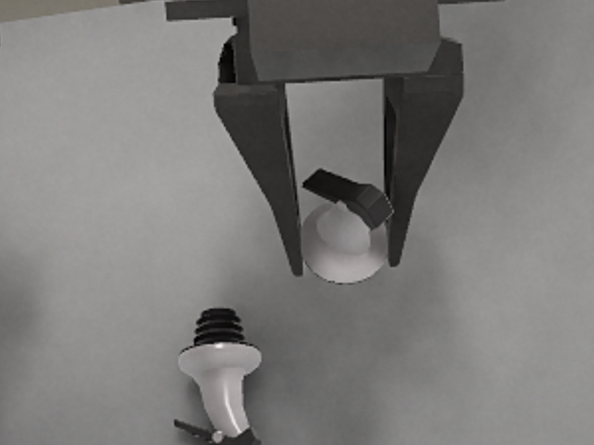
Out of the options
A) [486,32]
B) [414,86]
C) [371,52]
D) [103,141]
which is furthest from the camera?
[486,32]

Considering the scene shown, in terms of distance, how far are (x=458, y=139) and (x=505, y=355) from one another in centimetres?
14.8

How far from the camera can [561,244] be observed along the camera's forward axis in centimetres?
40.8

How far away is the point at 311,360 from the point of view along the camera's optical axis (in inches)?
14.50

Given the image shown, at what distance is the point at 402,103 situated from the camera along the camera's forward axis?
0.865 feet

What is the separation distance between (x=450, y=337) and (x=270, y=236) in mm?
106

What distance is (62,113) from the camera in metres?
0.51

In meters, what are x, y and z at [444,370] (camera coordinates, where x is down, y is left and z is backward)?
(0.063, -0.063, -0.360)

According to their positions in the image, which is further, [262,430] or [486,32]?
[486,32]

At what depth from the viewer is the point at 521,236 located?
41.3 centimetres

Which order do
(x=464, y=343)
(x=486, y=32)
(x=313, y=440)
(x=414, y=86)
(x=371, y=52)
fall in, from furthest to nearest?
(x=486, y=32) → (x=464, y=343) → (x=313, y=440) → (x=414, y=86) → (x=371, y=52)

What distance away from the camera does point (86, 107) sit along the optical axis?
512mm

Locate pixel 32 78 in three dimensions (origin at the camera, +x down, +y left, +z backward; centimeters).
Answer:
(-9.1, 16.6, -53.8)

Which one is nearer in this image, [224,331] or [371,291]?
[224,331]

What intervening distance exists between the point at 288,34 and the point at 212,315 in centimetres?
18.4

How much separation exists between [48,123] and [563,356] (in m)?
0.32

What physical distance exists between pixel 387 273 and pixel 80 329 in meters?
0.14

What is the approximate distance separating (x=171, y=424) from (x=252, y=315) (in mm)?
64

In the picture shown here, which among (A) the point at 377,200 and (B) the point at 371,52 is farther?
(A) the point at 377,200

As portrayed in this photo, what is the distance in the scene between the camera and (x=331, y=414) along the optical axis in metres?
0.35

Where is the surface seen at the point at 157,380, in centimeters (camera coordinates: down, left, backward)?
(6.8, 6.0, -36.6)

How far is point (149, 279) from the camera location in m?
0.41

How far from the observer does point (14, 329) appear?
0.39 m
